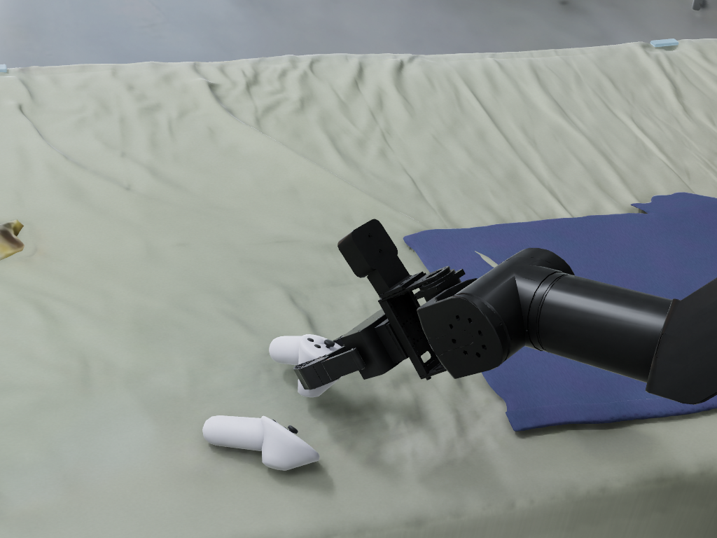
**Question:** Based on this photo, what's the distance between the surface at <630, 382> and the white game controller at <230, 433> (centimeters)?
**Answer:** 52

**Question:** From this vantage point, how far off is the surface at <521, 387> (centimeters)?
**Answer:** 133

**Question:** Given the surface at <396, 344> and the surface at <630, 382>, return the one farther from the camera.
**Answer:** surface at <630, 382>

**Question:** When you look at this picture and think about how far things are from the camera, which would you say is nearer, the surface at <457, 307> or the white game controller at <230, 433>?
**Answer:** surface at <457, 307>

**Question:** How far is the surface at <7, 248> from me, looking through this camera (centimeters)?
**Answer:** 147

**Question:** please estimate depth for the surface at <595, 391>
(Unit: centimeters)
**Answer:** 134

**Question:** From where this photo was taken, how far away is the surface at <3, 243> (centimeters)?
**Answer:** 147

